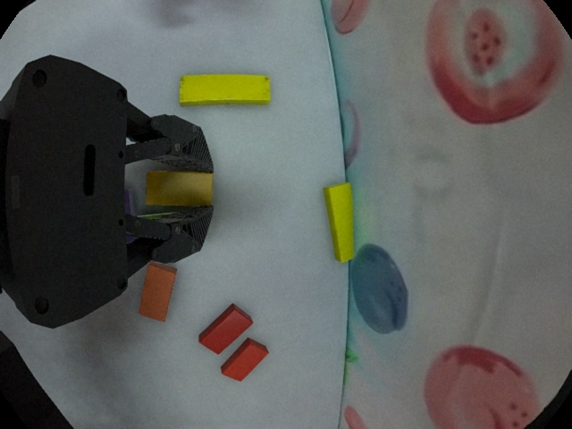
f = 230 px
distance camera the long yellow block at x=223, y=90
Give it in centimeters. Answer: roughly 19.7 cm
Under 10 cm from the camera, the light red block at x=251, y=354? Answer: no
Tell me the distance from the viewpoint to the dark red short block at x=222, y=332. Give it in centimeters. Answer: roughly 22.3 cm
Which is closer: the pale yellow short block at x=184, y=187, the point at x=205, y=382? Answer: the pale yellow short block at x=184, y=187
